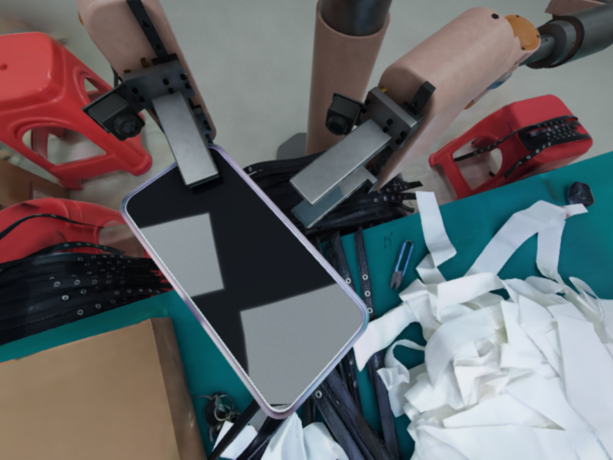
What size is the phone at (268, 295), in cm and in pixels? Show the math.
True span ≈ 17.3 cm
Opposite edges: (172, 163), (327, 375)
Span in pixels = √((327 − 172)² + (375 − 163)²) = 263 px
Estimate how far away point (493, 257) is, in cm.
51.3
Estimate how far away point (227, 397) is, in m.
0.399
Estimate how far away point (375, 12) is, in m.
0.520
